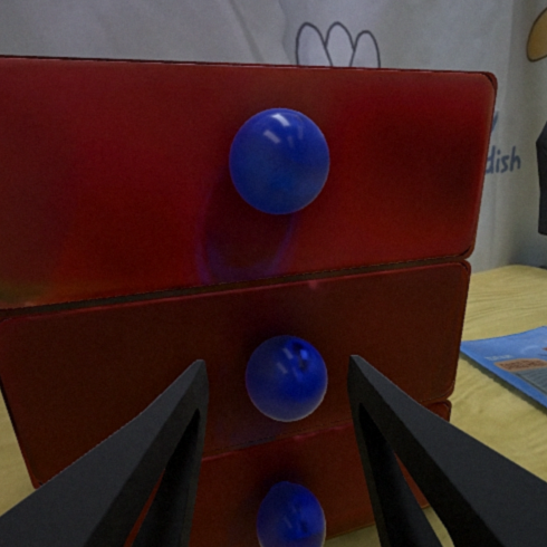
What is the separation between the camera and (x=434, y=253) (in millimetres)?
141

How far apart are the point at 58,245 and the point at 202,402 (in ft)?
0.220

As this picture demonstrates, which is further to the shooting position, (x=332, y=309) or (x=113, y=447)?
(x=332, y=309)

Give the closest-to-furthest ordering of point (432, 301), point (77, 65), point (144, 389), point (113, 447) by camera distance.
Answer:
point (113, 447), point (77, 65), point (144, 389), point (432, 301)

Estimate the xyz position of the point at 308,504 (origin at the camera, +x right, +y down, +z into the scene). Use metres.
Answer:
(0.015, 0.096, 0.137)

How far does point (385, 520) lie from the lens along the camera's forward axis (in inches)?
3.22

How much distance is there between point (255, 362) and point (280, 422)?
48 mm

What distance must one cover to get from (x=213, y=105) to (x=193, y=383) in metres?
0.085

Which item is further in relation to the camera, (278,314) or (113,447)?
(278,314)

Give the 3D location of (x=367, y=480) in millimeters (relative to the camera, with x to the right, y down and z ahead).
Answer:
(27, 59, 93)

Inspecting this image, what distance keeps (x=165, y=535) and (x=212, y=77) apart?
12.7 centimetres

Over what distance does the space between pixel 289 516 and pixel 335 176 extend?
0.440 feet

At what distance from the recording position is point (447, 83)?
0.121 meters

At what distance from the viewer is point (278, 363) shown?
108mm

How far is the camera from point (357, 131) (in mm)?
118

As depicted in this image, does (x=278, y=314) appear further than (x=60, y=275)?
Yes

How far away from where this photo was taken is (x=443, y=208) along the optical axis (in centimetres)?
13.6

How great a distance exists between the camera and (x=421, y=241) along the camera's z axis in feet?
0.451

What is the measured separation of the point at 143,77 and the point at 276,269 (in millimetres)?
74

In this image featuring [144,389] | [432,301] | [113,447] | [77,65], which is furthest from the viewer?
[432,301]

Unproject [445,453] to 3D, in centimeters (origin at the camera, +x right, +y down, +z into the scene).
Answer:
(3.0, 3.2, 5.8)

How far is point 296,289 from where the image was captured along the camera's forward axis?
0.129 meters

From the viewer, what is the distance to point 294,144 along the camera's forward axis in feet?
0.276
